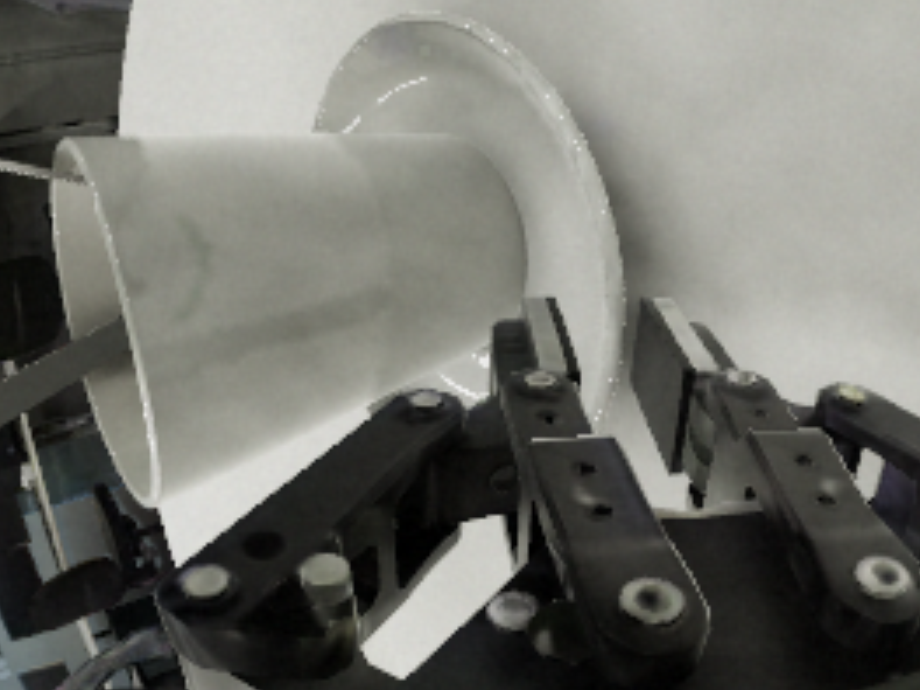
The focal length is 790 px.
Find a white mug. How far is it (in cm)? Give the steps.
Position in the image: (411, 264)
Edges: (290, 133), (290, 444)
Apparent size = 444 - 133 = 311 px
Real size ≈ 7.2 cm
Distance = focal length * real size / apparent size = 790 * 7.2 / 311 = 18.3 cm
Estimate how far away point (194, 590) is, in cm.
7.7
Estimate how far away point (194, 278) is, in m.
0.143
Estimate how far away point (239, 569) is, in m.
0.082
